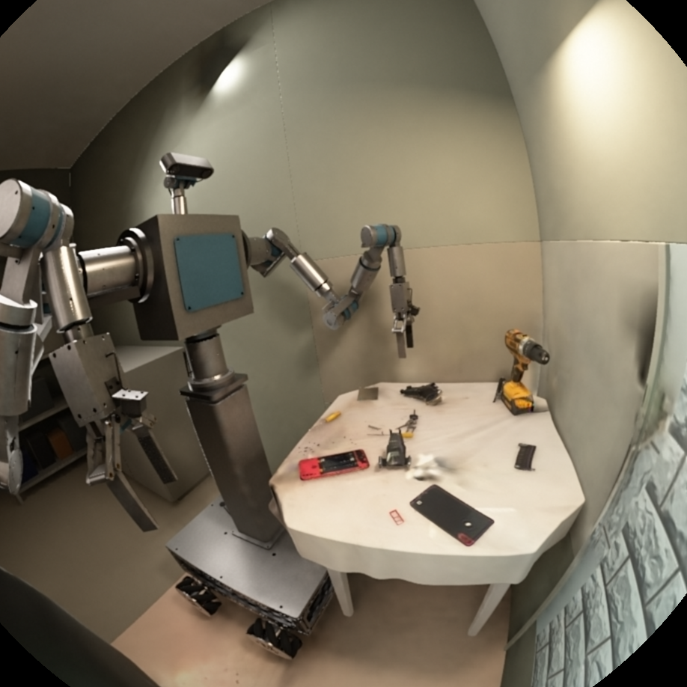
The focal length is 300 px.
Question: Given point (506,358) and the black phone holder at (395,453), return the one closer to the camera.
Answer: the black phone holder at (395,453)

Question: Camera-to-yellow cordless drill at (514,338) range, in millimeters?
Answer: 770 mm

Question: Tell me the distance from the camera to point (251,492). I need it in millimeters.
Answer: 807 mm

Question: Is the gap between the camera and the red phone at (332,468) smaller than 1000 mm?
Answer: yep

Question: is point (364,474) nearer to camera compared to the black rounded rectangular panel at (434,510)
Answer: nope

Question: Please verify whether the lens is less than 700 mm from point (359,156).
Answer: nope

Question: camera to point (464,221) distance pls
I need it in millimeters.
Answer: 902 mm

